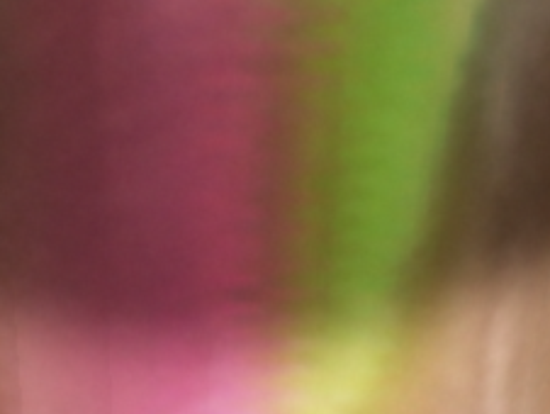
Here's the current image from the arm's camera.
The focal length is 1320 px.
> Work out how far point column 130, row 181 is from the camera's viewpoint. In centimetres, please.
5.0
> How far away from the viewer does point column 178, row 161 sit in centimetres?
4.9
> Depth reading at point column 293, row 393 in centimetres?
5.5
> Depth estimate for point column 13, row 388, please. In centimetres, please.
5.6
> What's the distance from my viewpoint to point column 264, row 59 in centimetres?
4.7
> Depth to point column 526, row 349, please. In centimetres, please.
6.0
